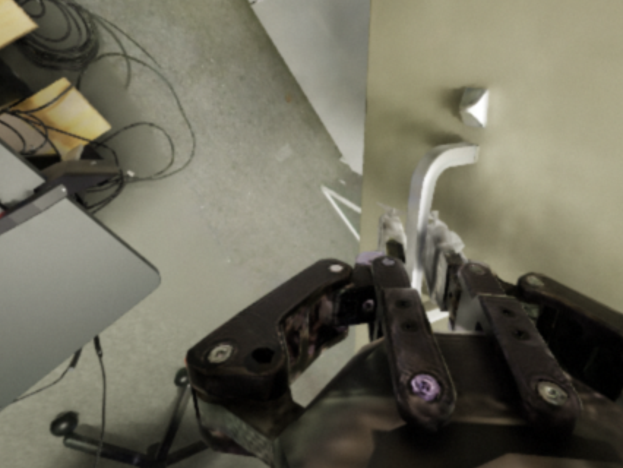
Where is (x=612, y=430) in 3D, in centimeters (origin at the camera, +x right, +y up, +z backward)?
(6.2, -3.9, -6.4)

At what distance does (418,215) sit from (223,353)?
0.101 m

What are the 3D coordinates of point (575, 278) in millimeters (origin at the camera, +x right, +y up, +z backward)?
(101, -16, -121)

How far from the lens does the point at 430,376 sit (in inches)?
2.76

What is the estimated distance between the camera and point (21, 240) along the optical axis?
1.476ft

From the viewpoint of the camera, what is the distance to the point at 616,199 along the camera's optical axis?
103 mm

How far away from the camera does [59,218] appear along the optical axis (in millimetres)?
456

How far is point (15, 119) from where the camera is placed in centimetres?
90.3

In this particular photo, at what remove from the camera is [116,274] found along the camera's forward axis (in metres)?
0.506

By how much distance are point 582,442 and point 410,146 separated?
0.525 ft

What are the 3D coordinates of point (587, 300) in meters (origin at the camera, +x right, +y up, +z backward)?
(0.087, -0.020, -0.099)

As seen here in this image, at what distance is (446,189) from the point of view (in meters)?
0.174

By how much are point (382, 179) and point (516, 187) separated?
98mm

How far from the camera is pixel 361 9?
0.599 metres

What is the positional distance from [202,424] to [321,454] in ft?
0.124

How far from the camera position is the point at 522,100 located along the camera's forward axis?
12.7 cm
